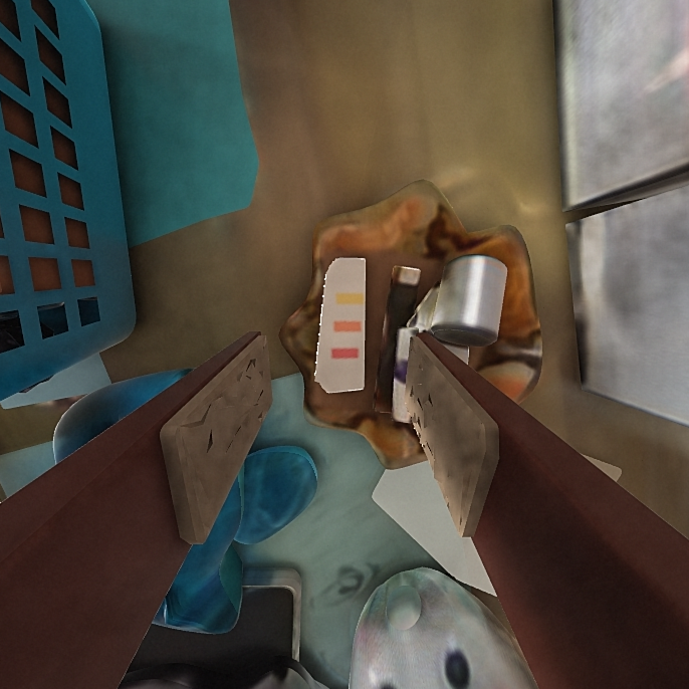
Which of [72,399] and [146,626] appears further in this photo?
[72,399]

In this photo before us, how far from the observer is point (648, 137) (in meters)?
0.101

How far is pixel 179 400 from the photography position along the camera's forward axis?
0.037m

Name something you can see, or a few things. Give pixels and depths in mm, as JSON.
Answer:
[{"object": "white rectangular block", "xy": [349, 330], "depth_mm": 134}, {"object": "blue plastic basket", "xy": [79, 41], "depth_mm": 100}]

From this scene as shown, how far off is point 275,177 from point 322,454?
18.3 cm

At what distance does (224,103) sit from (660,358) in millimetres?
283

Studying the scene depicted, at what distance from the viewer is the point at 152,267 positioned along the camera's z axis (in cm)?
14.3

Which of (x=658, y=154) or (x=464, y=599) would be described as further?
(x=464, y=599)

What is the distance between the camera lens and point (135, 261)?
0.464 ft

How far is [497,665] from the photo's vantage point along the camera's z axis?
0.142 m

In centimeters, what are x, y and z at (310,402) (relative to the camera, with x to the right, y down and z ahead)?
(-1.9, 3.1, 14.2)

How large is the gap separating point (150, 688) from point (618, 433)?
0.376m

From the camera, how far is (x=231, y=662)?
0.629 feet

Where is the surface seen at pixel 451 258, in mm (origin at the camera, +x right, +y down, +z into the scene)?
(66, -55, 138)

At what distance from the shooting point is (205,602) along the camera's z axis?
0.472 feet

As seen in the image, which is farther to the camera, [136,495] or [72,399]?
[72,399]

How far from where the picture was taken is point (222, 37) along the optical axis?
0.390 ft

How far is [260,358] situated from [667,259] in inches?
7.75
